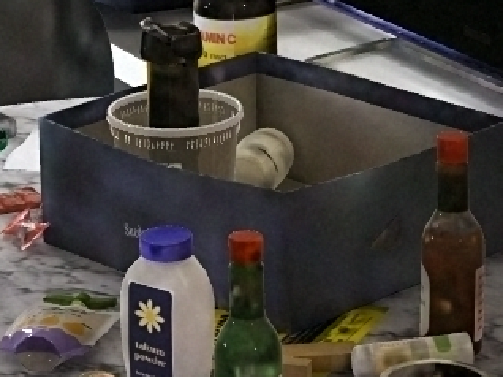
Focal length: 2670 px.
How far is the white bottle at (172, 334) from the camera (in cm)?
211.3
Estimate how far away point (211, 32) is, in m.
2.621
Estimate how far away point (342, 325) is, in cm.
215.7
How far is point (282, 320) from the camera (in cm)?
214.5
